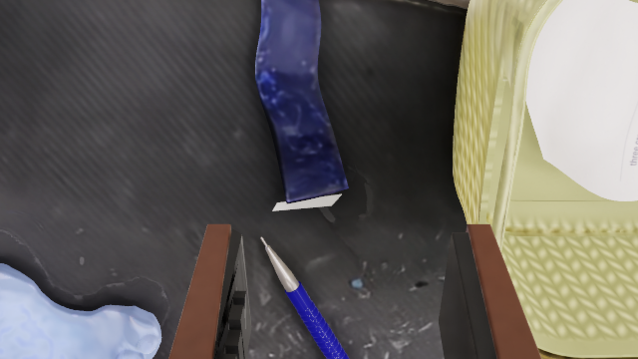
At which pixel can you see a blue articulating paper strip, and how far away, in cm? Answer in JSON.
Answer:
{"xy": [281, 57], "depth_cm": 25.2}

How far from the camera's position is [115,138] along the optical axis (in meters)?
0.266

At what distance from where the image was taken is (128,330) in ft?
0.913

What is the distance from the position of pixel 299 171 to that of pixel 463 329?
14.8 centimetres

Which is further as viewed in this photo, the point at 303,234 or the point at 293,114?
the point at 303,234

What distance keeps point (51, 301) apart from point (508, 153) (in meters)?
0.188

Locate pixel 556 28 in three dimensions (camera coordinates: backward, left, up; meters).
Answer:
(-0.224, -0.070, 0.045)

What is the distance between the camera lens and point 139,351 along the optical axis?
11.07 inches

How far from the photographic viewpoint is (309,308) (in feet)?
0.953

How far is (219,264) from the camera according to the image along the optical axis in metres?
0.131

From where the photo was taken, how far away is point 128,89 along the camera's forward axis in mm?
260

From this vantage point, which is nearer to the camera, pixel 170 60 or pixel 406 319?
pixel 170 60

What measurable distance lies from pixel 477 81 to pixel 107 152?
0.131 meters

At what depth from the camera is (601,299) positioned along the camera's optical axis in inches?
9.57

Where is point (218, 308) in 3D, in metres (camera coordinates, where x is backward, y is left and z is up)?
(-0.124, 0.016, -0.021)

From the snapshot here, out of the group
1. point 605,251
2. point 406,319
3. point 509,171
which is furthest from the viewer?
point 406,319

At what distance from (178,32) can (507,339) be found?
6.74 inches

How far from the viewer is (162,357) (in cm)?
30.4
